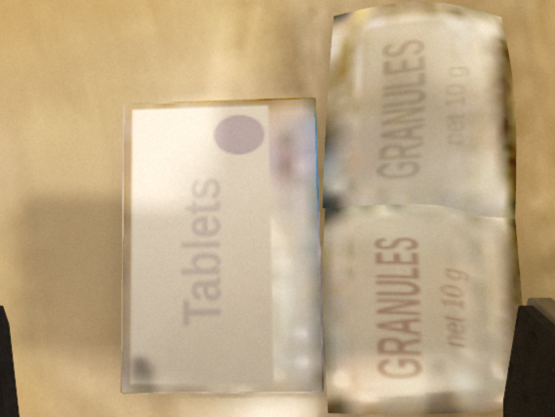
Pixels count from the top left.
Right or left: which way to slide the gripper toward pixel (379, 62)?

right

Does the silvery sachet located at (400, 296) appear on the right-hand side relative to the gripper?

Yes

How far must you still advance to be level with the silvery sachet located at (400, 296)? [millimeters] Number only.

94

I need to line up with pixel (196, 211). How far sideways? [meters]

left by 0.023

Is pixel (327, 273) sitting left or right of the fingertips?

right

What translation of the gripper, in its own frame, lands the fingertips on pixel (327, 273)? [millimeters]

right by 23; down by 22; forward by 99

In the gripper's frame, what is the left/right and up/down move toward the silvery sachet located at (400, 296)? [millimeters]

right by 49; down by 29

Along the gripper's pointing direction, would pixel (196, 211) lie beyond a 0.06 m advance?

Yes

